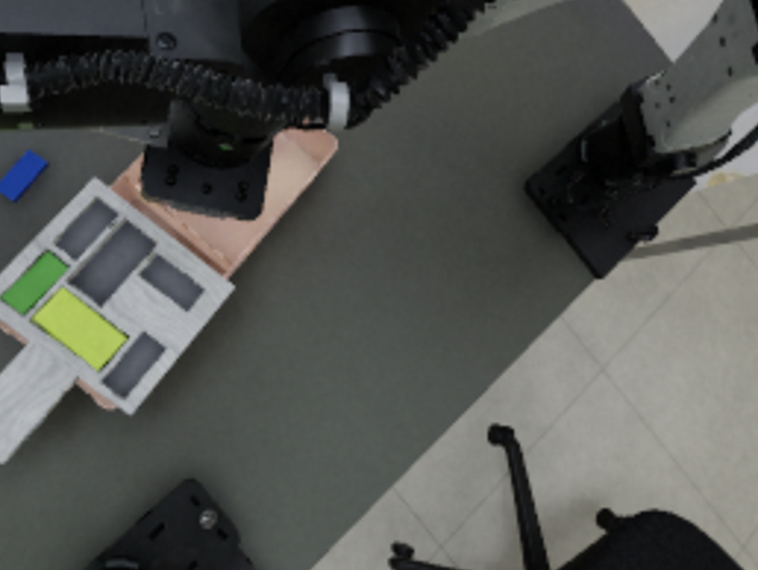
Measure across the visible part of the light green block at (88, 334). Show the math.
Real size ~ 5.9 cm
Edge pixels: (48, 302), (114, 355)
Apparent size = sqrt((114 - 48)**2 + (355 - 302)**2) = 85 px
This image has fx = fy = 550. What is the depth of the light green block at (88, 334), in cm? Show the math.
Distance from the camera = focal length * real size / apparent size = 550 * 5.9 / 85 = 38.2 cm
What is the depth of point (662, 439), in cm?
143.2
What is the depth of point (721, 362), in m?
1.52
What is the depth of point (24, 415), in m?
0.37
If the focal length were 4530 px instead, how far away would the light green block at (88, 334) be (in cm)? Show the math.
Distance from the camera = focal length * real size / apparent size = 4530 * 5.9 / 85 = 314.4 cm
